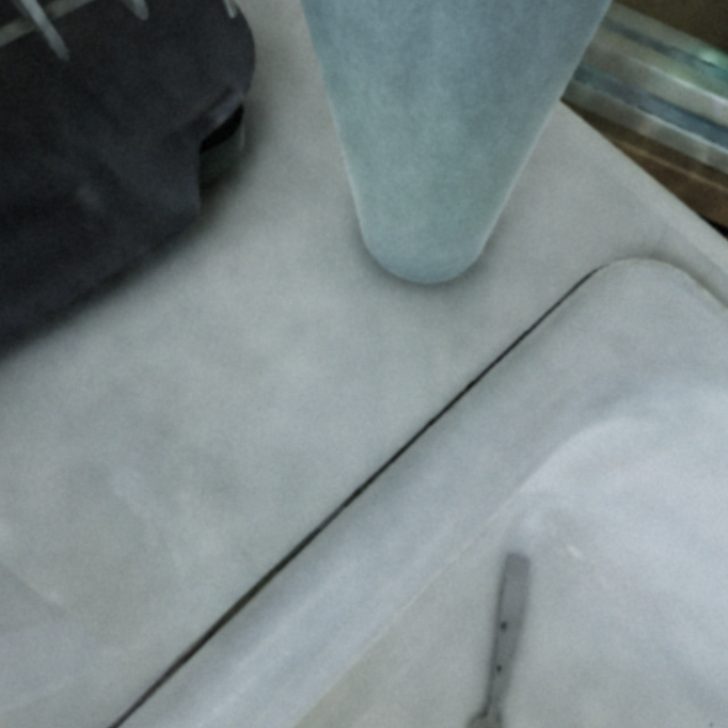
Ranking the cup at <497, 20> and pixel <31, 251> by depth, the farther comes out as pixel <31, 251>.
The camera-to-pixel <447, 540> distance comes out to 13.4 centimeters.
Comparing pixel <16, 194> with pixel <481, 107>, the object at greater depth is pixel <16, 194>.
